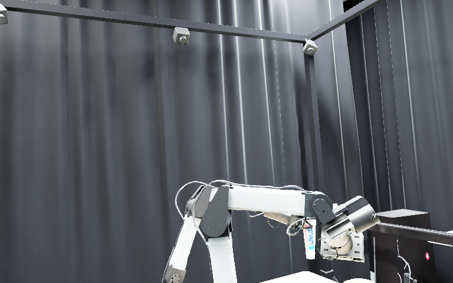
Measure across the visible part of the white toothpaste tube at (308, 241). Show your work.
Physical size ≈ 15.5 cm
Opposite edges: (308, 258), (309, 220)
Apparent size = √((309 − 308)² + (258 − 220)²) = 38 px
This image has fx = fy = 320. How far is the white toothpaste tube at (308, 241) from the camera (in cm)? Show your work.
Distance = focal length × physical size / apparent size = 320 × 15.5 / 38 = 130.5 cm
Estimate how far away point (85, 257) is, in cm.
202.9
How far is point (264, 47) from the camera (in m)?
2.518
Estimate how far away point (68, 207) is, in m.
2.018
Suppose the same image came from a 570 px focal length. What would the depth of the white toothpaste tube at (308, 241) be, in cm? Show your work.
Distance = focal length × physical size / apparent size = 570 × 15.5 / 38 = 232.5 cm
